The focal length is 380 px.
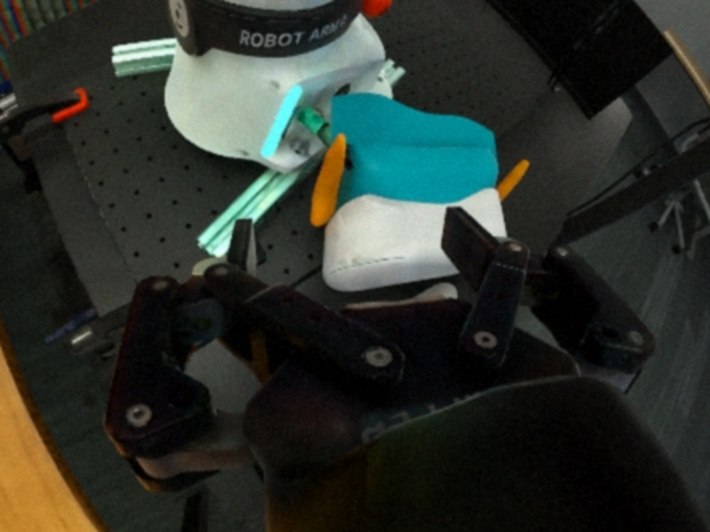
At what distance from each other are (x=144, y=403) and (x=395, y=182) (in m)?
0.227

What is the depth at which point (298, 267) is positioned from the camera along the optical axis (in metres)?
0.323

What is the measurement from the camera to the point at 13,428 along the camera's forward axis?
0.675ft

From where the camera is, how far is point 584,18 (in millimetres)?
477

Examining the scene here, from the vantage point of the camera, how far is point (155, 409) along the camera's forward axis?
0.214ft

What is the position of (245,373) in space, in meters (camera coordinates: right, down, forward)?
(-0.087, 0.090, 0.296)

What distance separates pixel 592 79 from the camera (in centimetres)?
55.0

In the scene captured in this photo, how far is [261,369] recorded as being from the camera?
0.105 metres

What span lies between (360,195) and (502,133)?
0.307m

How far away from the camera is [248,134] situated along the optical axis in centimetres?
26.6

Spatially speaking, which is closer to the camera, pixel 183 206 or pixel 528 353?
pixel 528 353

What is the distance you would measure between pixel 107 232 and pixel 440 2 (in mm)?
602

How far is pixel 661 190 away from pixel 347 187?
1.207 feet

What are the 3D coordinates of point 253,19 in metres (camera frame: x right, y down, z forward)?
(-0.052, -0.133, 0.171)

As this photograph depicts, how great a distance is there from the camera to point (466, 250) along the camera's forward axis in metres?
0.152

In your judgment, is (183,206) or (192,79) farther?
(183,206)

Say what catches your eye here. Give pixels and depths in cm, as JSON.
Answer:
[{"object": "white teal block", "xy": [421, 182], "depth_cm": 27.1}]

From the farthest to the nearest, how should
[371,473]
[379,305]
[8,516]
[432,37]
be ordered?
[432,37]
[8,516]
[379,305]
[371,473]
